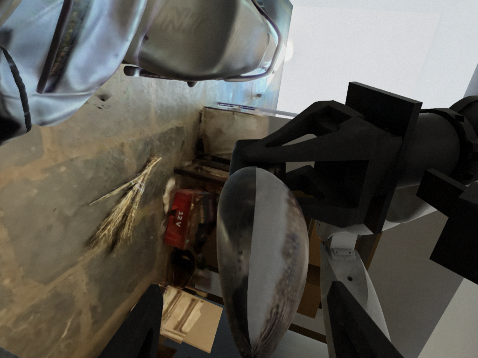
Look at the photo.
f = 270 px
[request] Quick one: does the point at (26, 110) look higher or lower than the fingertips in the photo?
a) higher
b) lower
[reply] a)
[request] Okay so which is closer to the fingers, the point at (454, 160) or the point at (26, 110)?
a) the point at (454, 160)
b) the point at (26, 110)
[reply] a)
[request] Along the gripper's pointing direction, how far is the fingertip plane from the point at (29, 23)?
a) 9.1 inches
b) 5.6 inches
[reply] a)
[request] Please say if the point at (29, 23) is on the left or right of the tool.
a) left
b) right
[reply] a)
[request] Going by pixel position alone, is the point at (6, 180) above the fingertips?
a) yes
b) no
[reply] a)
